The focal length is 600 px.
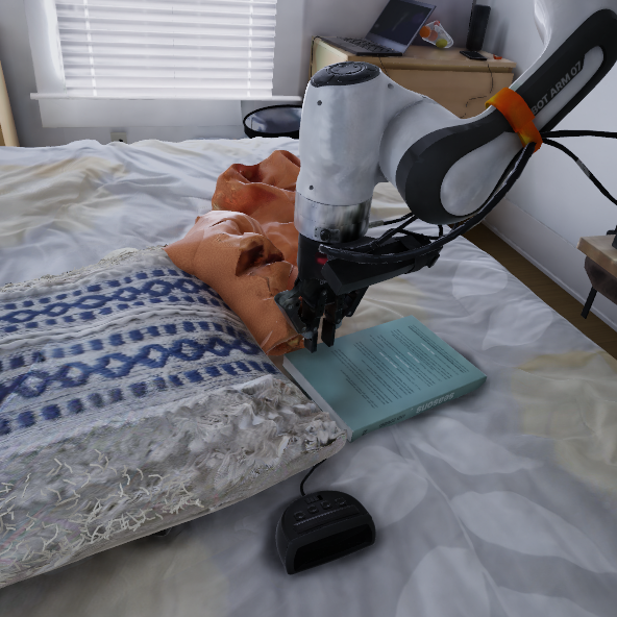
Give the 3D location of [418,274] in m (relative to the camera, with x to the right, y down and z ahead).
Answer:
(0.199, -0.061, 1.082)

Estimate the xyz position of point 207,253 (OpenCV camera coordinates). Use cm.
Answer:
(-13.9, -7.6, 82.8)

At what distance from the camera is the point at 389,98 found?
2.021 feet

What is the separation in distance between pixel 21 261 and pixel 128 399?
552 millimetres

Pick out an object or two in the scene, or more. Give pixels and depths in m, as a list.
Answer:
- black electronic gadget [335,537]: 0.588 m
- throw pillow [120,366]: 0.647 m
- teal book [389,372]: 0.807 m
- laptop [358,49]: 2.458 m

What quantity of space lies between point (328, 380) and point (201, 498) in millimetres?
263

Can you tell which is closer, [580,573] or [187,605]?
[187,605]

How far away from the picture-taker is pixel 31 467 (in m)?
0.54

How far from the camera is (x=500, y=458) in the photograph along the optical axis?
0.72m

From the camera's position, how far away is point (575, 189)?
240.7 cm

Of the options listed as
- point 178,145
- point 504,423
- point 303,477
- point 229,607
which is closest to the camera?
point 229,607

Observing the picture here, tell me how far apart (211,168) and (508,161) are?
0.92 meters

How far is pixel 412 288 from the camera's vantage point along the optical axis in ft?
3.44

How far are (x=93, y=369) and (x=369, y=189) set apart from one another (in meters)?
0.36

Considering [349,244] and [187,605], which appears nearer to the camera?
[187,605]

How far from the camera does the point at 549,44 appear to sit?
0.57 m

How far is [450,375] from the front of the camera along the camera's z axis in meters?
0.82

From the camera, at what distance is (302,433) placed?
0.63m
